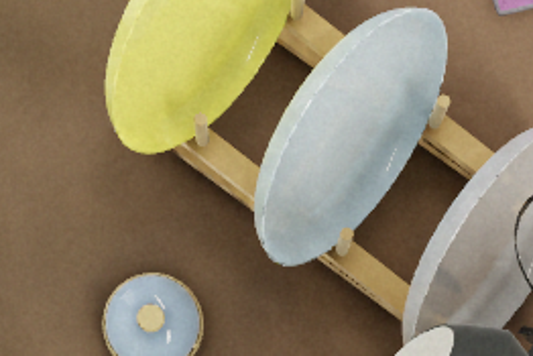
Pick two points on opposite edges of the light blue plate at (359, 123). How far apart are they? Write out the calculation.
Physical span ≈ 18.4 cm
Edge pixels: (271, 260), (423, 8)
Apparent span = √((423 - 271)² + (260 - 8)²) = 294 px
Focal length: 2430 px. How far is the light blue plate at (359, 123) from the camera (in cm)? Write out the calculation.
Depth = focal length · physical span / apparent span = 2430 · 18.4 / 294 = 152.1 cm
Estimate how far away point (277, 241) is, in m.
1.531
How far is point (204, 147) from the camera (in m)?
1.578
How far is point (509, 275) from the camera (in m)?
1.594
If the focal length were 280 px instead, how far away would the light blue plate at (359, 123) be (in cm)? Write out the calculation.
Depth = focal length · physical span / apparent span = 280 · 18.4 / 294 = 17.5 cm
